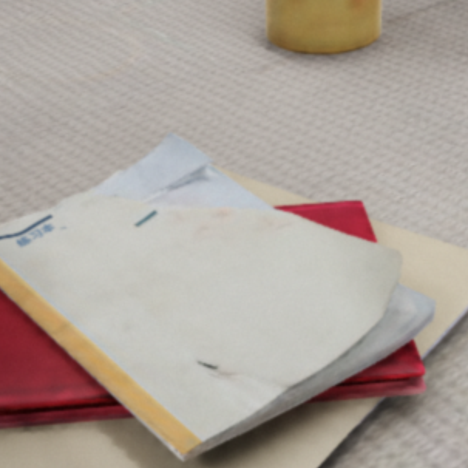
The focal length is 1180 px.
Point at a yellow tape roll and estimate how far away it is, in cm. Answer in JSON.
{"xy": [329, 2], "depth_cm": 86.4}
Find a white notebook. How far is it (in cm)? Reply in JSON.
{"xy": [247, 278], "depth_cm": 58.0}
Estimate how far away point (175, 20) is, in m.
0.967
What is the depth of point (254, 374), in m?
0.520
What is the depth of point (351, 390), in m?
0.537
